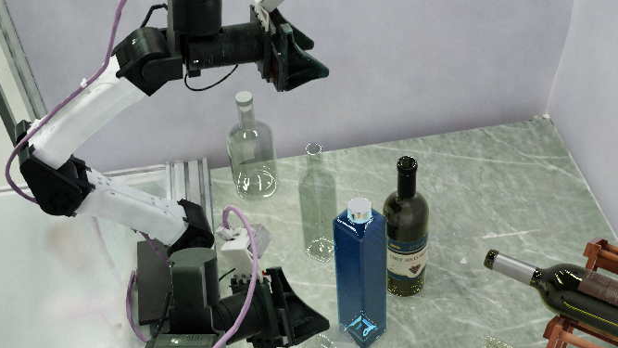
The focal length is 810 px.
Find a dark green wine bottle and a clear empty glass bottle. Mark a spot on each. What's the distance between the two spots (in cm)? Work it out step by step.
Dark green wine bottle: at (569, 290), depth ~ 107.9 cm
Clear empty glass bottle: at (312, 178), depth ~ 133.1 cm
Difference in the image plane ~ 35.3 cm
Depth difference = 133.1 - 107.9 = 25.2 cm
Distance = sqrt(difference in the image plane**2 + depth difference**2) = sqrt(35.3**2 + 25.2**2) = 43.4 cm
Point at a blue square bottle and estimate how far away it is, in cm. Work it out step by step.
Location: (355, 291)
Edge pixels: (335, 279), (387, 279)
Span in the image = 387 - 335 = 52 px
Actual span ~ 7.9 cm
Distance = focal length * actual span / span in the image = 810 * 7.9 / 52 = 123.1 cm
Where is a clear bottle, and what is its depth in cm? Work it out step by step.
Location: (259, 144)
Edge pixels: (228, 156), (275, 148)
Span in the image = sqrt((275 - 228)**2 + (156 - 148)**2) = 48 px
Actual span ~ 8.7 cm
Distance = focal length * actual span / span in the image = 810 * 8.7 / 48 = 146.8 cm
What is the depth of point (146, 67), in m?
1.098
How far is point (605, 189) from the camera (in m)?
1.481
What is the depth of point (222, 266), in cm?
148.2
